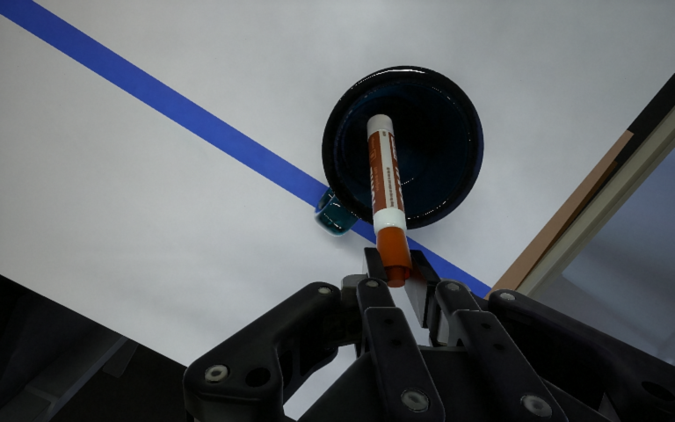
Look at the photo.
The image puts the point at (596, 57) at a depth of 0.276 meters.
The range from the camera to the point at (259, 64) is 0.277 meters.
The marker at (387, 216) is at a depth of 0.168 meters.
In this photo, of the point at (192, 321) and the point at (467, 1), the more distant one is the point at (192, 321).
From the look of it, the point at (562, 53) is 0.275 meters from the camera.
